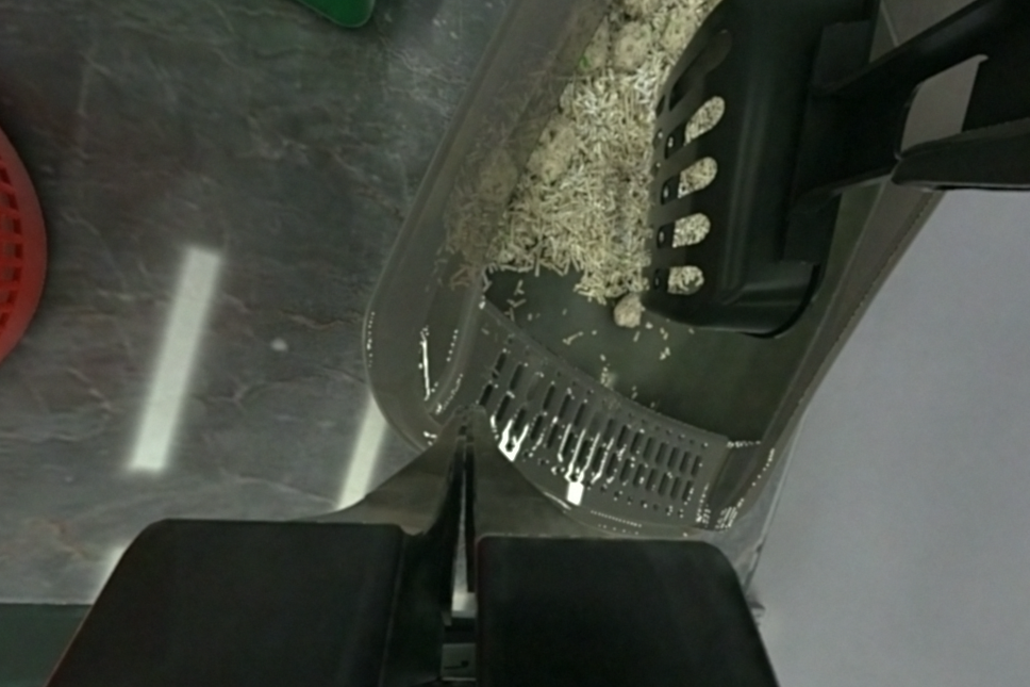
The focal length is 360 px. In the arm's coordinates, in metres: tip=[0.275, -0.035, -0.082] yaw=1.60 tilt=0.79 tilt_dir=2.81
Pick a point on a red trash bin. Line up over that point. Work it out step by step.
Red trash bin: pixel (16, 176)
Where the gripper would land: (461, 392)
Offset right in the picture ≈ -0.165 m
Offset up in the picture ≈ 0.080 m
Picture right, in the arm's axes = (cos(yaw), sin(yaw)) = (cos(1.60), sin(1.60)) = (-0.029, 1.000)
Picture up, in the arm's axes = (-sin(yaw), cos(yaw)) = (-1.000, -0.029)
Move = offset right * picture right + offset up * picture up = -0.165 * (-0.029, 1.000) + 0.080 * (-1.000, -0.029) = (-0.075, -0.167) m
Goal = tip + move = (0.275, -0.035) + (-0.075, -0.167) = (0.200, -0.202) m
Length of the move = sqrt((-0.075)^2 + (-0.167)^2) = 0.183 m
Lined up before moving (within 0.02 m)? 0.183 >= 0.02, so no
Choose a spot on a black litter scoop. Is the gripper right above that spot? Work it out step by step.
Black litter scoop: pixel (782, 166)
Where the gripper would land: (461, 392)
Offset right in the picture ≈ 0.066 m
Offset up in the picture ≈ 0.076 m
Picture right, in the arm's axes = (cos(yaw), sin(yaw)) = (cos(1.60), sin(1.60)) = (-0.029, 1.000)
Picture up, in the arm's axes = (-sin(yaw), cos(yaw)) = (-1.000, -0.029)
Move = offset right * picture right + offset up * picture up = 0.066 * (-0.029, 1.000) + 0.076 * (-1.000, -0.029) = (-0.078, 0.064) m
Goal = tip + move = (0.275, -0.035) + (-0.078, 0.064) = (0.197, 0.029) m
Length of the move = sqrt((-0.078)^2 + 0.064^2) = 0.101 m
Lined up (within 0.02 m)? 0.101 >= 0.02, so no
